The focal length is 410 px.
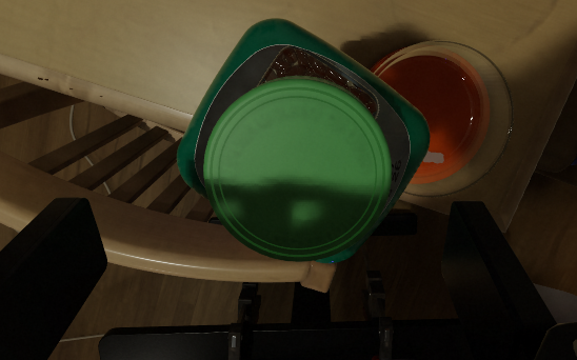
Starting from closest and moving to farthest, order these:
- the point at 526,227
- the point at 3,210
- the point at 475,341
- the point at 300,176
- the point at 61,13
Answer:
1. the point at 475,341
2. the point at 300,176
3. the point at 3,210
4. the point at 61,13
5. the point at 526,227

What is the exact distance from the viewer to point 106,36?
0.467m

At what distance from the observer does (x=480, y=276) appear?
0.248ft

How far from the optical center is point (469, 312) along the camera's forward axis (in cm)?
8.2

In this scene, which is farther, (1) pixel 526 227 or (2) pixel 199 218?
(1) pixel 526 227

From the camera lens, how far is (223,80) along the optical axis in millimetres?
150

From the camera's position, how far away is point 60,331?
9.1cm

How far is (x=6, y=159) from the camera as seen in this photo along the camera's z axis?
0.467 meters

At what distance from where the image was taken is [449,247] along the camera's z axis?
9.6 cm

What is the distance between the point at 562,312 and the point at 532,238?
1.443 m

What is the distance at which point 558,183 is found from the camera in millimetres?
1234

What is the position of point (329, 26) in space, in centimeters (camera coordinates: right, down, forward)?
(4.5, -16.8, 44.4)

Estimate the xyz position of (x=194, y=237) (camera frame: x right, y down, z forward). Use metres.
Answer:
(-0.099, 0.061, 0.449)

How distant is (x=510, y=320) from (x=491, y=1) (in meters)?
0.458

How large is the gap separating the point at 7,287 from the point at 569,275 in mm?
1608

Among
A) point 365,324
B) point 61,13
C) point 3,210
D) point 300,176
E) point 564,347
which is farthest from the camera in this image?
point 365,324

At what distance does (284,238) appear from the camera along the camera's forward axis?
0.426 feet

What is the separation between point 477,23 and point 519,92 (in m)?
0.091

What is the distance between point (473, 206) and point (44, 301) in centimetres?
9.1

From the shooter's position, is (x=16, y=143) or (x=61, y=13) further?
(x=16, y=143)

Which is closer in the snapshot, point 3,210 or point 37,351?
point 37,351

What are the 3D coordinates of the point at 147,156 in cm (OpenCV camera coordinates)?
(-43.2, -7.4, 131.6)

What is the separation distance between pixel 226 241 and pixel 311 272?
9.7 cm
